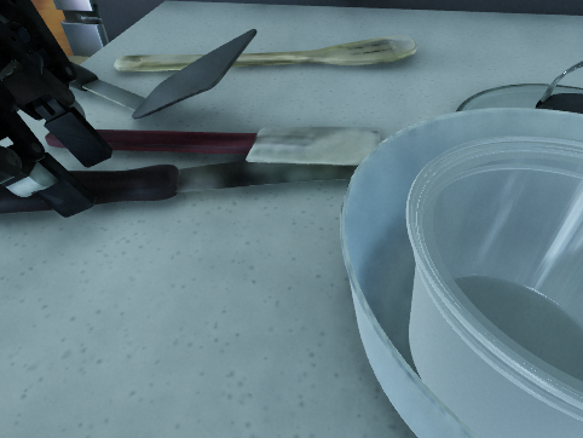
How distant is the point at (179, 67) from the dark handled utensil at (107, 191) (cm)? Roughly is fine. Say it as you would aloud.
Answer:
twenty centimetres
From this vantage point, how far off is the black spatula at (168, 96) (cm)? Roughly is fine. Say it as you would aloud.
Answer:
twenty-nine centimetres
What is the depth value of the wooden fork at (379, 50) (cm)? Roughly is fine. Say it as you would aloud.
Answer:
forty centimetres
